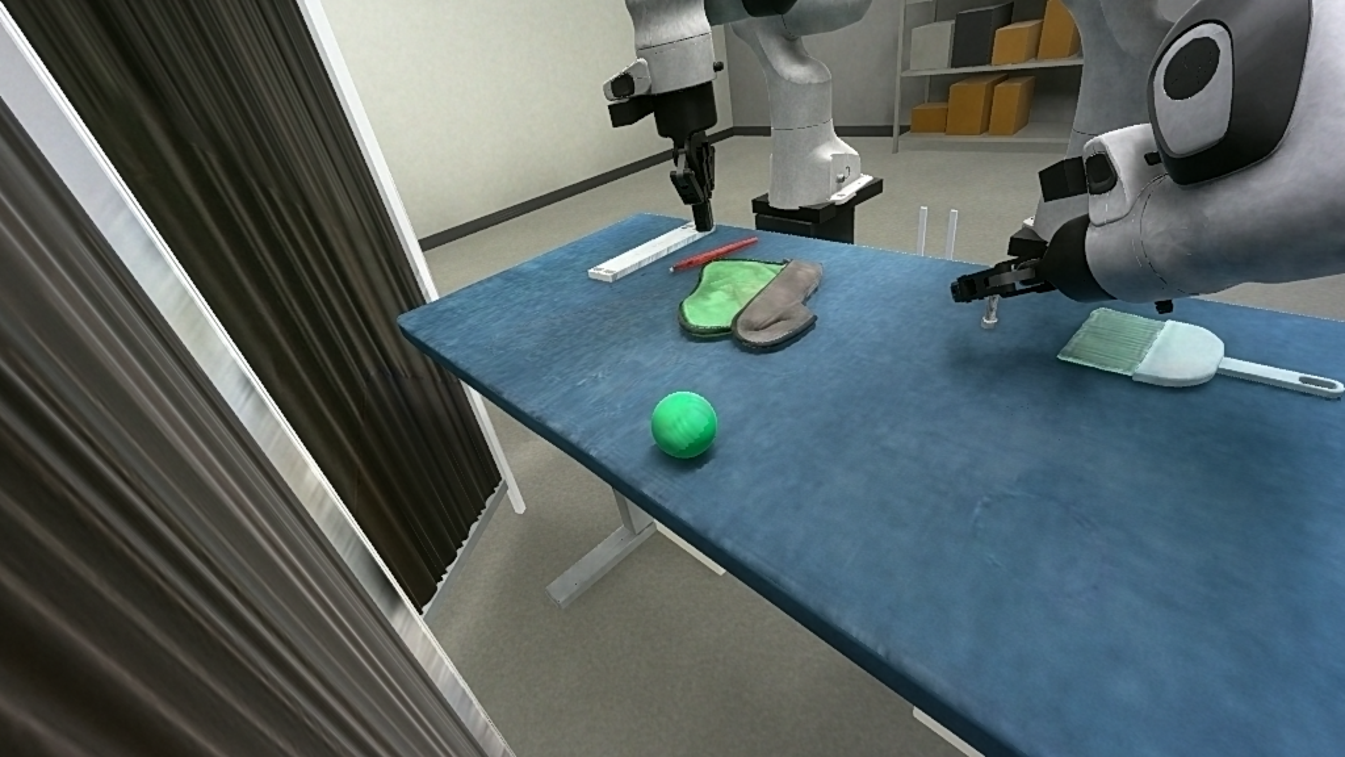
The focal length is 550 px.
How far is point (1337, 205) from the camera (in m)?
0.276
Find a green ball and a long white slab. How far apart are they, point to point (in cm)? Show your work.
Green ball: pixel (695, 419), depth ≈ 49.6 cm
Long white slab: pixel (654, 249), depth ≈ 100.6 cm
Offset across the image ≈ 28.0 cm
Depth offset = 100.6 - 49.6 = 51.0 cm
Total distance = √(offset across the image² + depth offset²) = √(28.0² + 51.0²) = 58.2 cm
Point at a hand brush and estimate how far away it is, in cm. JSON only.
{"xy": [1197, 358], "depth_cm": 51.7}
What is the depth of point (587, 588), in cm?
128.7
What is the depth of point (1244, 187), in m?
0.312
